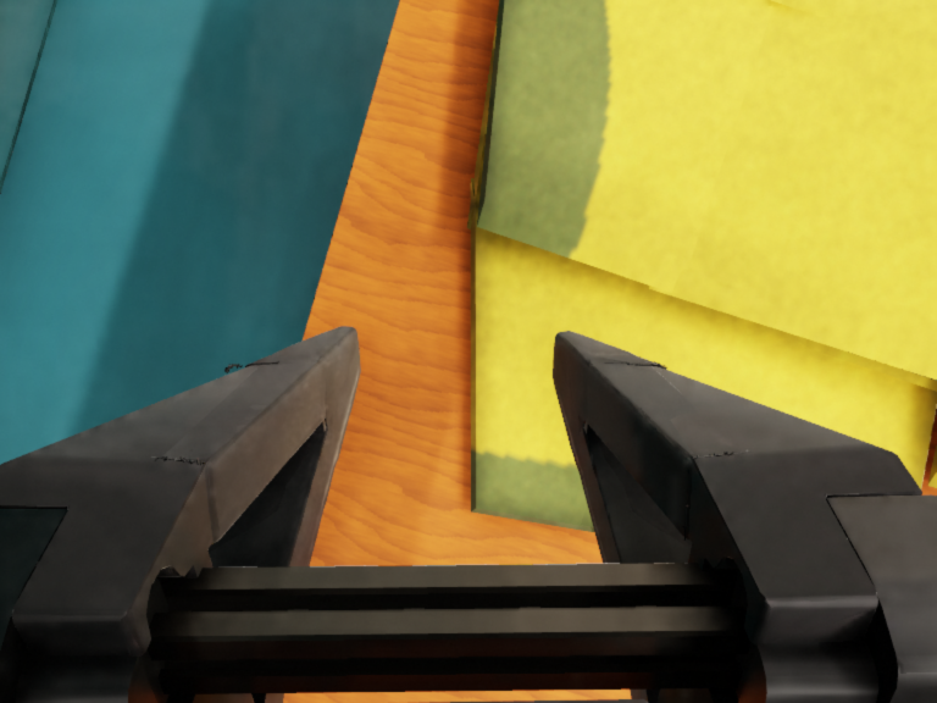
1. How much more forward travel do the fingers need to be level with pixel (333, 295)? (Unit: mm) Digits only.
34
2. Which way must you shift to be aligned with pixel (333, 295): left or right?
left
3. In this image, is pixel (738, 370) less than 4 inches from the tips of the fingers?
yes
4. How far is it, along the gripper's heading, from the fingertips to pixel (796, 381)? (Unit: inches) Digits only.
0.6
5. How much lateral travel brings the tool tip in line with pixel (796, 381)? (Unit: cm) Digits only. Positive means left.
-7.7
